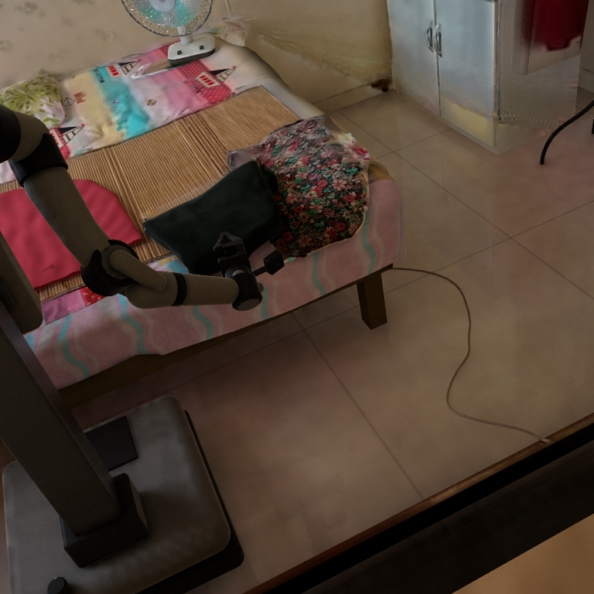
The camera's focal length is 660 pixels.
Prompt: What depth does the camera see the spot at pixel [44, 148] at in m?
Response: 1.10 m.

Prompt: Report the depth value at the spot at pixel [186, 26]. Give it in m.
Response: 2.60 m.

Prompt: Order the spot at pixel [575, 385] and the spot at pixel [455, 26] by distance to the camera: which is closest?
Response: The spot at pixel [575, 385].

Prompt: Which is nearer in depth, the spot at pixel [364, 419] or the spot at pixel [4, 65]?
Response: The spot at pixel [364, 419].

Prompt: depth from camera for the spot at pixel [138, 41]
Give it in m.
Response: 2.74 m.

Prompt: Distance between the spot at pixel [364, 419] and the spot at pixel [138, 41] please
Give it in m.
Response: 1.90 m.

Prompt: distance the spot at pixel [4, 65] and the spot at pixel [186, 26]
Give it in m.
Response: 0.74 m.

